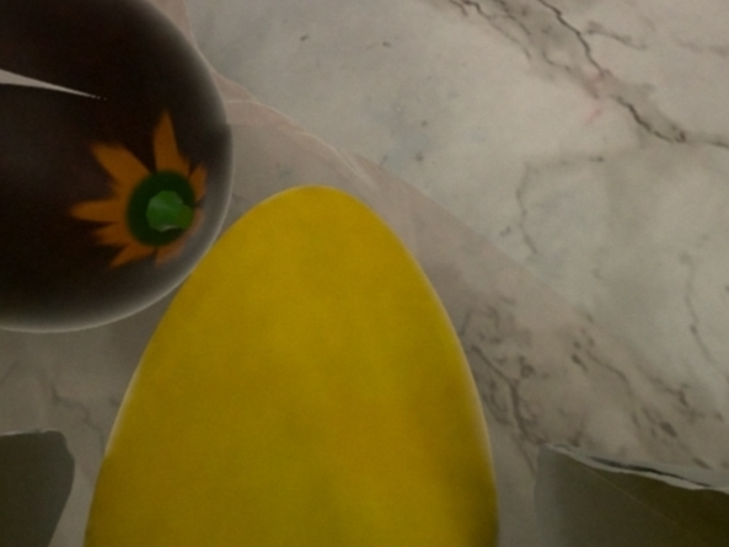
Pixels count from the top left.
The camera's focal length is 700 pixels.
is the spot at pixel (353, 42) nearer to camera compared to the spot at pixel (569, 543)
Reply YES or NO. NO
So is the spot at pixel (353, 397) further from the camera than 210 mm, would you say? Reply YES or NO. NO
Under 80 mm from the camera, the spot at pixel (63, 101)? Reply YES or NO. NO
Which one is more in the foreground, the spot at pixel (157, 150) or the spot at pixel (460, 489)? spot at pixel (460, 489)
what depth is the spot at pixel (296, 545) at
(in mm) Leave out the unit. 86
